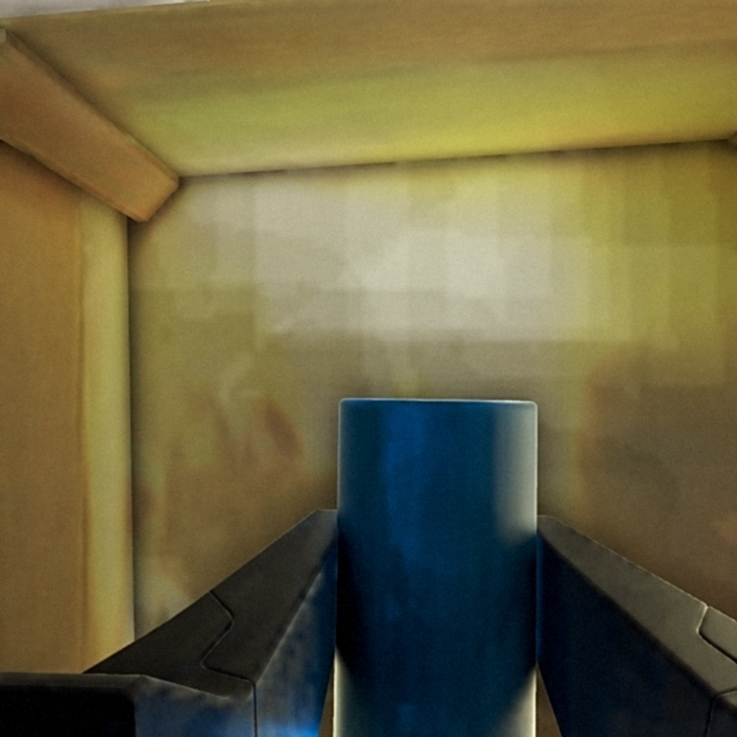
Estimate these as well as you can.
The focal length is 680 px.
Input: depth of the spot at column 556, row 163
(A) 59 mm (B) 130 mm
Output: (B)
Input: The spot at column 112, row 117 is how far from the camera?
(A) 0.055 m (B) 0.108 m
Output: (B)
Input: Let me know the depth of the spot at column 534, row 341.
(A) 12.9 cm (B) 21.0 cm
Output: (A)
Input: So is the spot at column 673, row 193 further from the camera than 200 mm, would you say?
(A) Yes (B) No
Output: (B)
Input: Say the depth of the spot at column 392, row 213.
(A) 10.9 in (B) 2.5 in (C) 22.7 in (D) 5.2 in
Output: (D)
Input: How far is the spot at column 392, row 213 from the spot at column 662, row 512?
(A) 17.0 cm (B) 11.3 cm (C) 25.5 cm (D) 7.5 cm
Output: (D)
